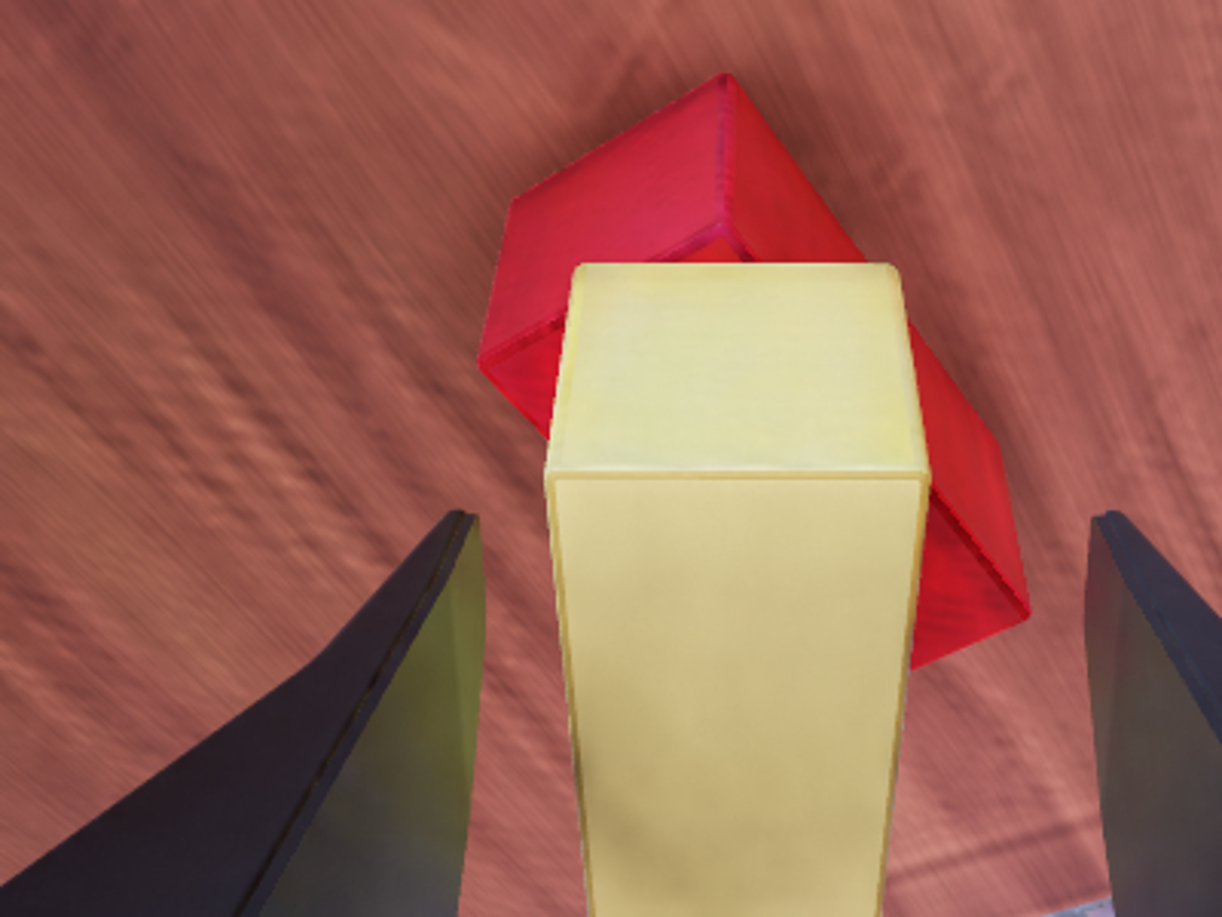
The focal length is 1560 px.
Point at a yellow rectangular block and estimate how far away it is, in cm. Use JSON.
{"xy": [808, 502], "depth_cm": 11.9}
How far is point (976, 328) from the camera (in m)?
0.181
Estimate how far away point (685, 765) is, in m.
0.138
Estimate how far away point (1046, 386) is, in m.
0.187
